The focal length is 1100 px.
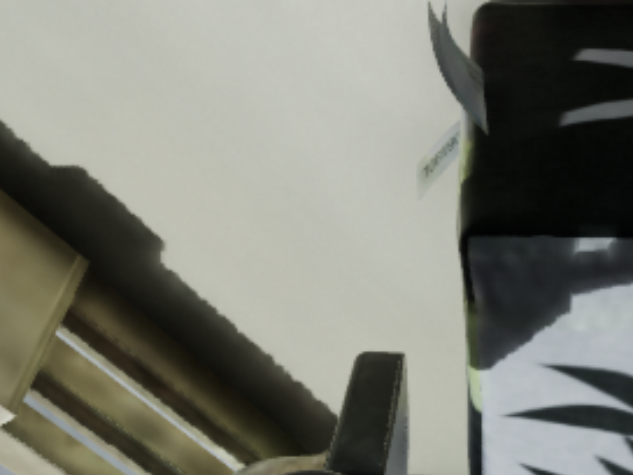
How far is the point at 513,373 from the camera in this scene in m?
0.171

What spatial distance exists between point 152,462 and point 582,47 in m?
0.142

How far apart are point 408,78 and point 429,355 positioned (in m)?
0.080

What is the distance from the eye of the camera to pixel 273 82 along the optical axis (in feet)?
0.774

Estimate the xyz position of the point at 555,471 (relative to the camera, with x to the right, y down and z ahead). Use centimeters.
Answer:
(4.1, 4.0, 18.4)

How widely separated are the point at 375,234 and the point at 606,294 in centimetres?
10.2

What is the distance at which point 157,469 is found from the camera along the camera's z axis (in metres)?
0.266

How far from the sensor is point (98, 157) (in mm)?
254

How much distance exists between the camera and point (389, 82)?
0.760ft

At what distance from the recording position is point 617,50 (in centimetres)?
18.8

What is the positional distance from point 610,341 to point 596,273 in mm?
14

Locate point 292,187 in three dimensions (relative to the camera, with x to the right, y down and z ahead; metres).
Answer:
(-0.005, -0.011, 0.252)

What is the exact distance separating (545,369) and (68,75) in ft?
0.414

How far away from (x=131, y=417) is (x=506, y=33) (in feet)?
0.418

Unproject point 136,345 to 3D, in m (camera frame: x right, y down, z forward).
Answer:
(-0.043, 0.026, 0.275)

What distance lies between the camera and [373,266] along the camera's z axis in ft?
0.863

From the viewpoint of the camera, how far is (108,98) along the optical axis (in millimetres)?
244

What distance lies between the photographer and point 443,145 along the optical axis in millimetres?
194
